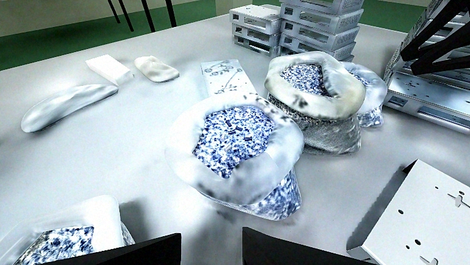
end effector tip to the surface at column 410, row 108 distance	37.0 cm
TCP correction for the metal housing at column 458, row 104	right by 34.8 cm, up by 10.4 cm
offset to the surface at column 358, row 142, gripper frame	right by 17.2 cm, up by 4.7 cm, forward by 13.8 cm
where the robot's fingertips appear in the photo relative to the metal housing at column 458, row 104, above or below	below
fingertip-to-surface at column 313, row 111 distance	15.1 cm
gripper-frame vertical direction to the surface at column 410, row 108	up
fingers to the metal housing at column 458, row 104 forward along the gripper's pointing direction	17.1 cm
